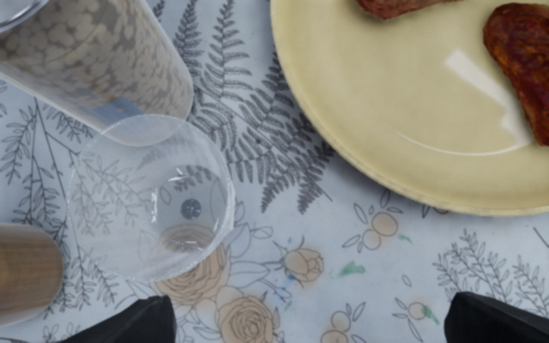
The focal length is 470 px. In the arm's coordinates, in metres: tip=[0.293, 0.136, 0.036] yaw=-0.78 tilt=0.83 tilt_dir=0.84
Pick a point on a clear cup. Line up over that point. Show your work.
Clear cup: pixel (156, 211)
Going straight down, the gripper lands at: (302, 260)
Offset right in the picture: about -0.071 m
Offset up in the picture: about 0.024 m
Picture right, in the arm's axes = (cos(yaw), sin(yaw)) = (cos(-0.78), sin(-0.78)) = (0.711, -0.703)
Picture up, in the arm's axes = (-sin(yaw), cos(yaw)) = (0.703, 0.711)
Move = offset right * picture right + offset up * picture up = -0.071 * (0.711, -0.703) + 0.024 * (0.703, 0.711) = (-0.034, 0.067) m
Goal = tip + move = (0.293, 0.136) + (-0.034, 0.067) = (0.259, 0.203) m
Distance to move = sqrt((-0.034)^2 + 0.067^2) = 0.075 m
Already lined up (within 0.02 m)? 0.075 >= 0.02, so no
